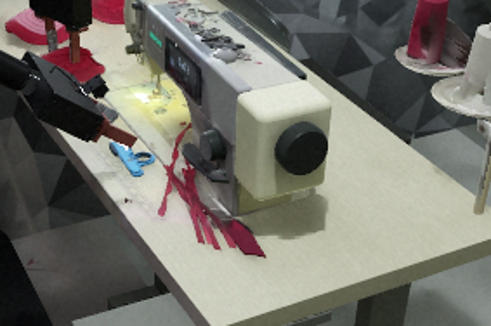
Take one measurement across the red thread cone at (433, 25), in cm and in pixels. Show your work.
Physical size ≈ 5.4 cm
Edge pixels: (413, 22), (445, 28)
Size in the image = √((445 - 413)² + (28 - 22)²) = 33 px
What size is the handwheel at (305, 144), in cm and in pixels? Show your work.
Physical size ≈ 7.6 cm
Edge pixels: (282, 168), (320, 129)
Size in the image = √((320 - 282)² + (168 - 129)²) = 54 px
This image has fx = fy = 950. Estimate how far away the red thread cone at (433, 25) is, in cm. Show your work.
Distance = focal length · physical size / size in the image = 950 · 5.4 / 33 = 155.5 cm
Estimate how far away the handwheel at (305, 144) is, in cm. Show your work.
Distance = focal length · physical size / size in the image = 950 · 7.6 / 54 = 133.7 cm
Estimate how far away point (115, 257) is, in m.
2.65
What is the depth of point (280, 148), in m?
1.31
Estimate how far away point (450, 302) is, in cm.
252.3
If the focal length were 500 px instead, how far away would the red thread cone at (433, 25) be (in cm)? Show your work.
Distance = focal length · physical size / size in the image = 500 · 5.4 / 33 = 81.8 cm
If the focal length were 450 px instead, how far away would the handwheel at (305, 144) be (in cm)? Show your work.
Distance = focal length · physical size / size in the image = 450 · 7.6 / 54 = 63.3 cm
